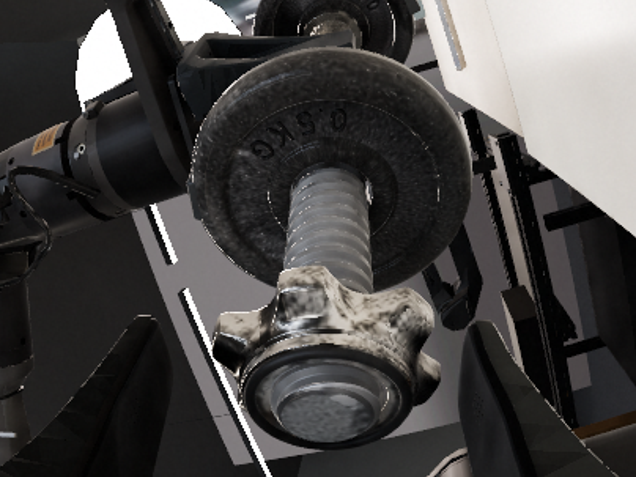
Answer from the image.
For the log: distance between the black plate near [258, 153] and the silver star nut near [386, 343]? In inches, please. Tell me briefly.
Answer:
About 3.3 in, straight-line.
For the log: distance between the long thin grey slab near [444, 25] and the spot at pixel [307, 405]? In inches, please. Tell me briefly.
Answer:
About 55.8 in, straight-line.
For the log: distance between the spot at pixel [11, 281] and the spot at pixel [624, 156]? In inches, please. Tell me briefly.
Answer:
About 16.3 in, straight-line.
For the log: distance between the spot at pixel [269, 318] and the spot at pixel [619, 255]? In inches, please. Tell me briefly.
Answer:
About 51.1 in, straight-line.
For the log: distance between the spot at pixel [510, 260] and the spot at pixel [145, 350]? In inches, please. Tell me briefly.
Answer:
About 66.7 in, straight-line.
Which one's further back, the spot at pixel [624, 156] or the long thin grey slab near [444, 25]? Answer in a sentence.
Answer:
The long thin grey slab near [444, 25] lies farther out.
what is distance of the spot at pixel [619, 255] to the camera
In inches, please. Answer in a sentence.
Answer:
I'd say 48.2 in.
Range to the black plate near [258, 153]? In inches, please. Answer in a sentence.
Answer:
It's 7.2 in away.
